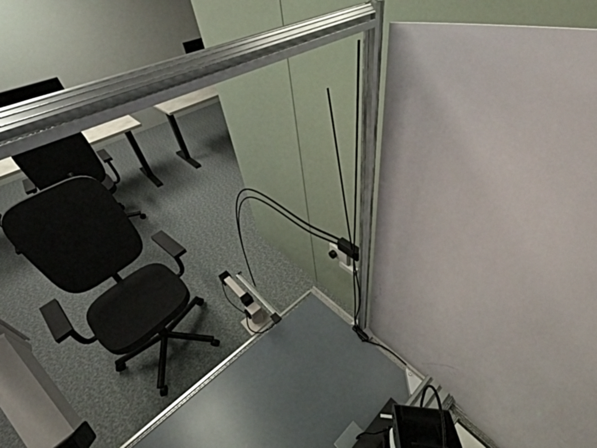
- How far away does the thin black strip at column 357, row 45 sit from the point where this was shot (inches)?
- 19.3 inches
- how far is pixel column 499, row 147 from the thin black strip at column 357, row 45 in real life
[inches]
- 10.8 inches
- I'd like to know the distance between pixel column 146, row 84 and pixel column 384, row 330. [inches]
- 38.5 inches
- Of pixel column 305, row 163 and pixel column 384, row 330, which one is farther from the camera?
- pixel column 305, row 163
